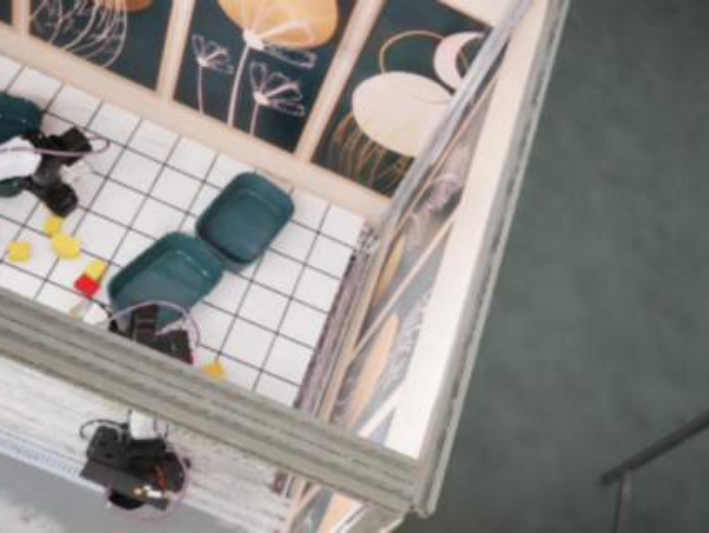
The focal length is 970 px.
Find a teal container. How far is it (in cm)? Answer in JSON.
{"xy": [265, 210], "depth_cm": 234.2}
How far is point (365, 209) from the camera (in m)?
2.41
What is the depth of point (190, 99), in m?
2.26
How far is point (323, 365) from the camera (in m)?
2.26
